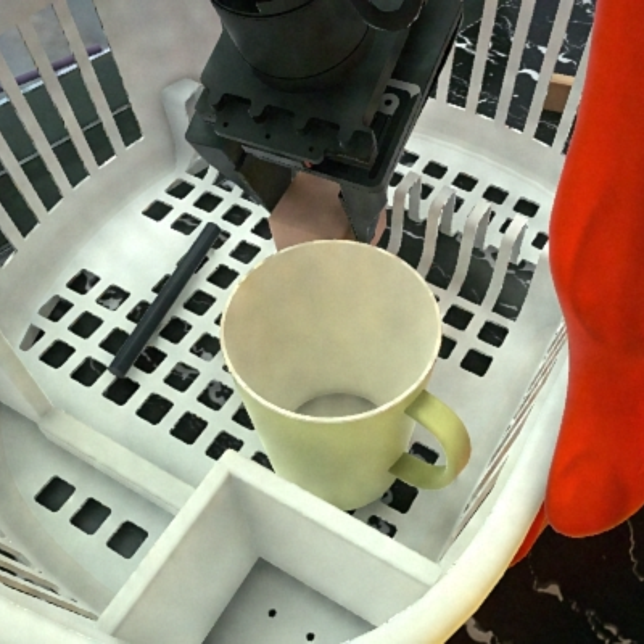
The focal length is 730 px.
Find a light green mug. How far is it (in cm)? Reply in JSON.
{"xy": [337, 409], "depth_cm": 37.8}
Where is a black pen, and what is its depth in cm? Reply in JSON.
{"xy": [177, 284], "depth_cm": 41.5}
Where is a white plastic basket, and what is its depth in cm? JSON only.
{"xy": [202, 554], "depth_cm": 26.7}
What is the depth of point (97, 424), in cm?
37.2
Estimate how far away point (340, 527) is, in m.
0.25
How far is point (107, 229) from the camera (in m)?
0.45
